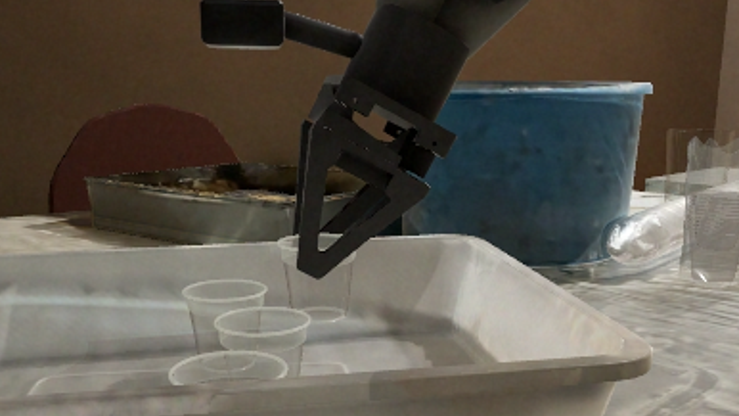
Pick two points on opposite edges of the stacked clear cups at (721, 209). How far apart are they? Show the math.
Real size ≈ 12.2 cm
Edges: (716, 287), (726, 143)
Size in pixels = √((726 - 716)² + (287 - 143)²) = 144 px
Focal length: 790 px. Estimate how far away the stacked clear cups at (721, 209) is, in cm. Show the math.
Distance from the camera = focal length · real size / size in pixels = 790 · 12.2 / 144 = 66.9 cm
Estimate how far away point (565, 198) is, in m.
0.70
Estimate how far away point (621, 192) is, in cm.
73.3
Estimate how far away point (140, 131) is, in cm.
162.4
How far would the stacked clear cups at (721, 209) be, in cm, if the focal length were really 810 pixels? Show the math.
Distance from the camera = focal length · real size / size in pixels = 810 · 12.2 / 144 = 68.6 cm
